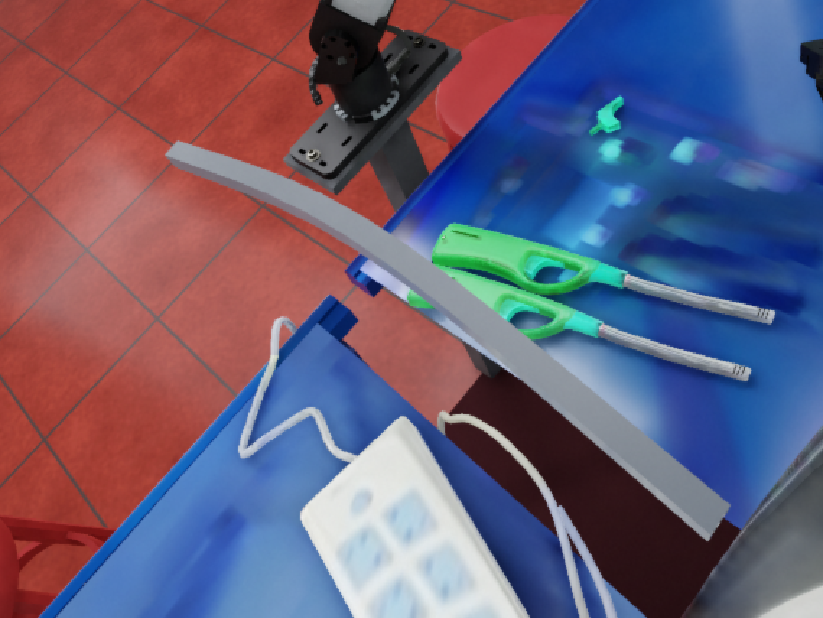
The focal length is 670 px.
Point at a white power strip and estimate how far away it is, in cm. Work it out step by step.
Pixel: (400, 560)
Endpoints: (339, 591), (469, 514)
Apparent span = √((469 - 339)² + (591 - 514)²) = 151 px
True span ≈ 10.6 cm
Depth = focal length × true span / apparent span = 670 × 10.6 / 151 = 47.0 cm
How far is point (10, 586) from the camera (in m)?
0.984
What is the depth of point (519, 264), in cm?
55.6
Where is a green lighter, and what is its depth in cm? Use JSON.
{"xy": [508, 301], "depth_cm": 54.8}
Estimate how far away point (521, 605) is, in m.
0.449
